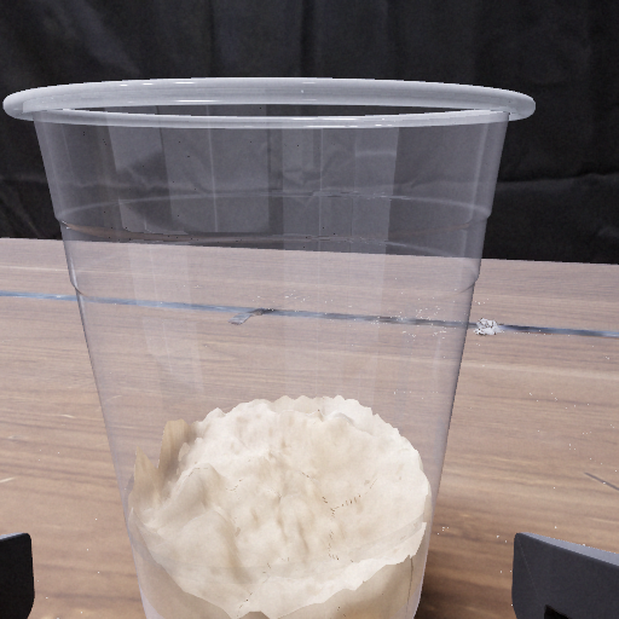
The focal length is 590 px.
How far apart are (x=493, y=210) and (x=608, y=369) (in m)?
0.353

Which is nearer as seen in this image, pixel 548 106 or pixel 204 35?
pixel 548 106

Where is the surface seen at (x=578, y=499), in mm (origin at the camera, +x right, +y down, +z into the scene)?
(93, 66, 203)

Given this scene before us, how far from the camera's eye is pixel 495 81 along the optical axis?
24.14 inches

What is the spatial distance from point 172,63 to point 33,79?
185mm

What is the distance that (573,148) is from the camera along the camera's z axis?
0.615m

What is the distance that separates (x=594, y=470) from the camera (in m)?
0.221

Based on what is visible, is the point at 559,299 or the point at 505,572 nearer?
the point at 505,572

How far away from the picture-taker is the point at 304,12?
635 mm

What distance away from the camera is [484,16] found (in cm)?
60.2

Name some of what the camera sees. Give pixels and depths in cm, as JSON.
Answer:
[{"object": "clear cup", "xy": [358, 273], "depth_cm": 8.4}]

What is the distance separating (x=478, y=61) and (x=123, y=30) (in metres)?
0.403

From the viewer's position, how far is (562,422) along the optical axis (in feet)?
0.854

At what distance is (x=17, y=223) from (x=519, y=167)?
64.6cm

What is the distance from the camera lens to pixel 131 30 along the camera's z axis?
26.89 inches

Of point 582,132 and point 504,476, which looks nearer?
point 504,476

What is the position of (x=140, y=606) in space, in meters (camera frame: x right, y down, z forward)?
(-0.045, 0.079, 0.156)

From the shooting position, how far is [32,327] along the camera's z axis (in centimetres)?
40.1
